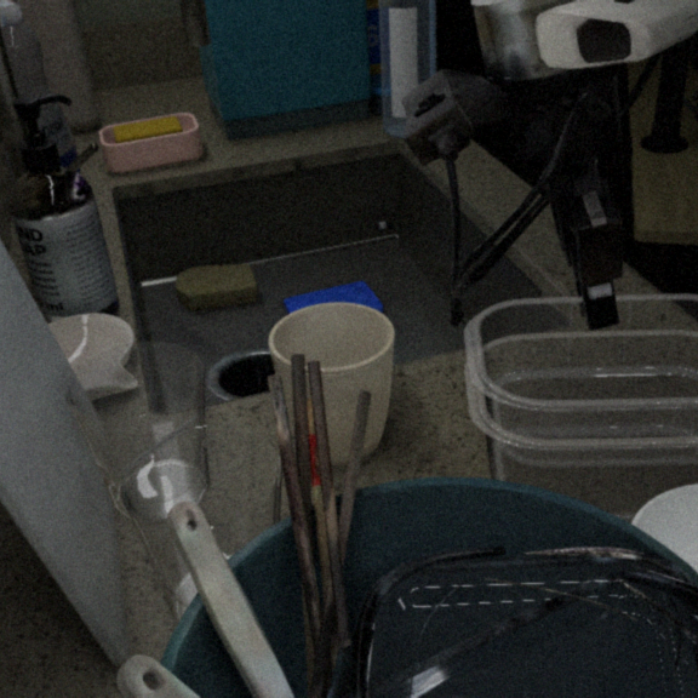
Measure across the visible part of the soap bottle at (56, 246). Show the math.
Physical size ≈ 7.4 cm
Opposite edges: (23, 255), (104, 235)
Size in pixels = sqrt((104 - 23)^2 + (255 - 235)^2) = 83 px
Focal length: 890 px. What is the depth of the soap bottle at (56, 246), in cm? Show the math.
Distance = focal length * physical size / size in pixels = 890 * 7.4 / 83 = 79.3 cm
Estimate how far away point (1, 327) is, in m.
0.529
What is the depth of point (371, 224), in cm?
129.7
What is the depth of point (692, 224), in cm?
106.1
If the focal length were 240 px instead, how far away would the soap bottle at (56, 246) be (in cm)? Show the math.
Distance = focal length * physical size / size in pixels = 240 * 7.4 / 83 = 21.4 cm
